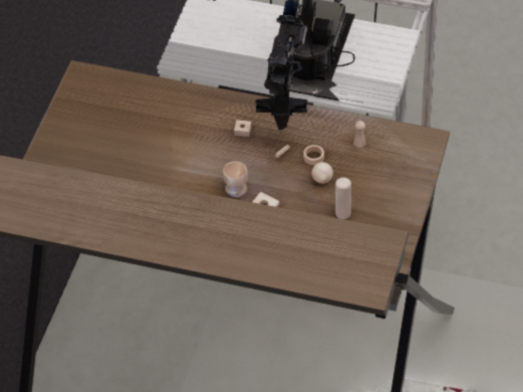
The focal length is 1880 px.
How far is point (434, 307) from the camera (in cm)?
390.3
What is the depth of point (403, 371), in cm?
376.9
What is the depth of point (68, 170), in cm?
351.1
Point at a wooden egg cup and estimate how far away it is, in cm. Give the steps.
Location: (233, 188)
Opposite edges: (235, 161), (235, 197)
Size in the image = 197 − 161 = 36 px
Real size ≈ 7.0 cm
Distance = focal length × real size / size in the image = 1880 × 7.0 / 36 = 365.6 cm
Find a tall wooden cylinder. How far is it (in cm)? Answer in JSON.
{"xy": [339, 194], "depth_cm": 355.0}
